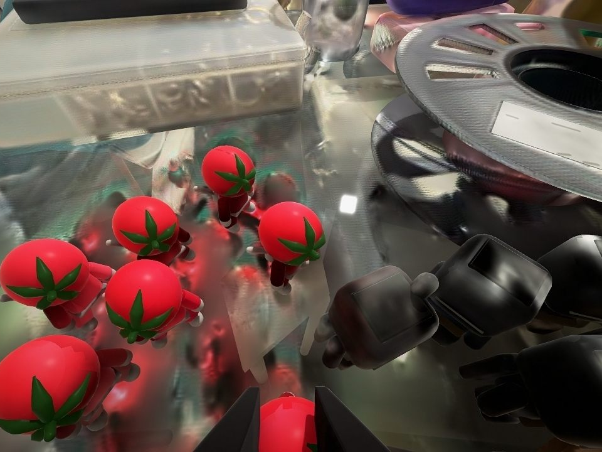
**Question:** The spot at pixel (553, 146) vs the red tomato toy at (133, 299), which is nearer the lens?
**Answer:** red tomato toy at (133, 299)

**Question:** I'm wondering how far the spot at pixel (108, 291) is from the red tomato toy at (133, 299). Give it in mm. Leave out the unit.
**Answer:** 10

**Question:** Distance from the spot at pixel (553, 146) to the spot at pixel (88, 9) (mm)? Leave out the unit.
**Answer:** 323

**Question:** what is distance of the spot at pixel (247, 201) to the camera
Give it in mm. Leave out the unit.
**Answer:** 154

